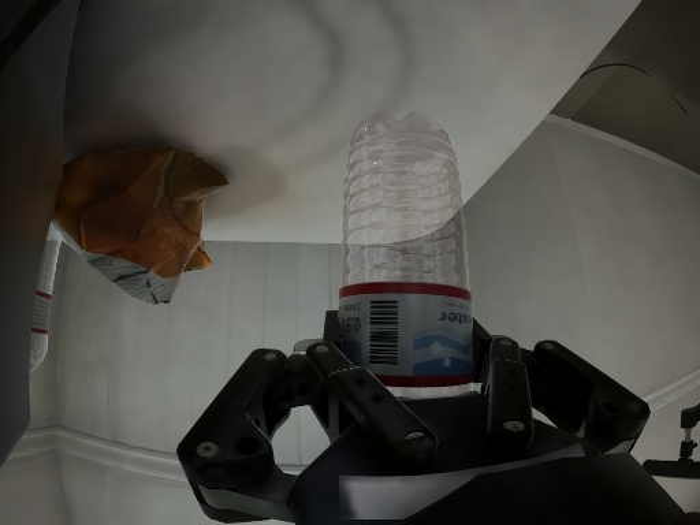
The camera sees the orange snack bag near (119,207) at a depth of 17.6 cm.
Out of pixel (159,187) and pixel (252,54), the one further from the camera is pixel (159,187).
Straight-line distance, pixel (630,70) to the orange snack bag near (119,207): 147.8 cm.
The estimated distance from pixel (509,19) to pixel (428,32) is 3.9 cm.
